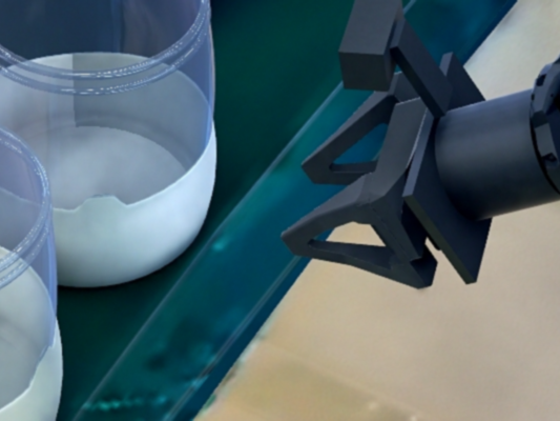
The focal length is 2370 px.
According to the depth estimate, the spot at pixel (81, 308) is 1.50 metres from the camera.
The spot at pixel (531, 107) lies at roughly 1.13 metres from the camera.
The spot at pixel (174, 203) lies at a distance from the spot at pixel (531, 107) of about 0.40 metres.
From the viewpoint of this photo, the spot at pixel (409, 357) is 1.47 metres away.
